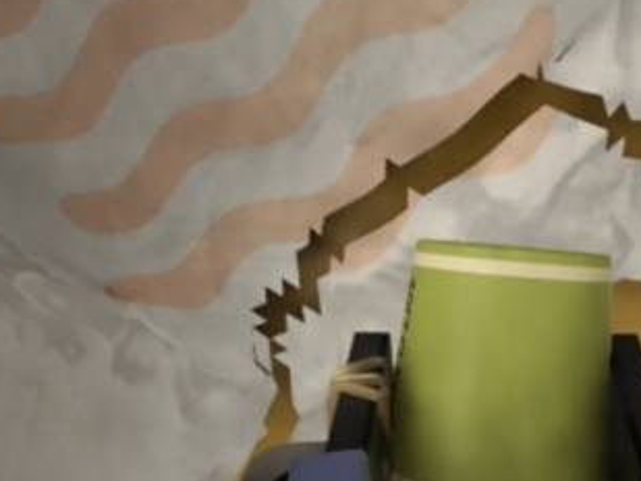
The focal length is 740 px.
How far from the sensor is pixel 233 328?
0.295 metres

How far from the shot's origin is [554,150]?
226mm

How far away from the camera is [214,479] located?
282 millimetres

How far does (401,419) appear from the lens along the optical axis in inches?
4.95

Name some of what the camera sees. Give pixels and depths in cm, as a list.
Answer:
- green container [525, 423]: 11.3 cm

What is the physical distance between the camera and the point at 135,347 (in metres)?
0.303

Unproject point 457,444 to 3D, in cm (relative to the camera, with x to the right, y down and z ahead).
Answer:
(2.3, 3.3, 11.6)

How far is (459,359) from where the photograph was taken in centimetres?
11.7

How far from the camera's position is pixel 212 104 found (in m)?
0.298

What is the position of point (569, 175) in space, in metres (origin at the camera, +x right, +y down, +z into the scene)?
(0.079, -0.020, 0.219)

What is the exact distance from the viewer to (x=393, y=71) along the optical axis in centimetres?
26.2
